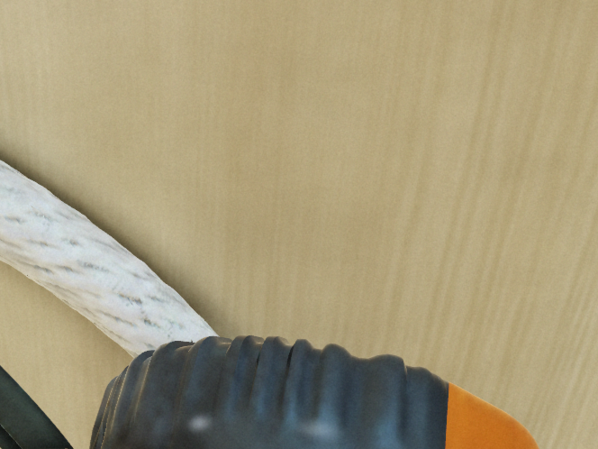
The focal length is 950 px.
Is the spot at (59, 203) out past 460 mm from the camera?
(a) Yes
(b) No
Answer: (b) No
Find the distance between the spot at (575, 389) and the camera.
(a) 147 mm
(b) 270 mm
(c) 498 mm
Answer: (b) 270 mm
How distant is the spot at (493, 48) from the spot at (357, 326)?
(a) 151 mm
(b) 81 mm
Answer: (b) 81 mm
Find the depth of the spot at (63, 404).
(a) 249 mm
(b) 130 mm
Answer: (a) 249 mm
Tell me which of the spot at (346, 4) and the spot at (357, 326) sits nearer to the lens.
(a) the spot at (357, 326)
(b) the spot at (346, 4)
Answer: (b) the spot at (346, 4)
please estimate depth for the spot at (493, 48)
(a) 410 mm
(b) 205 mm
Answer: (b) 205 mm
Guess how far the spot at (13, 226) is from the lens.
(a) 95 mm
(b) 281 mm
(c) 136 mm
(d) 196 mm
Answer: (d) 196 mm
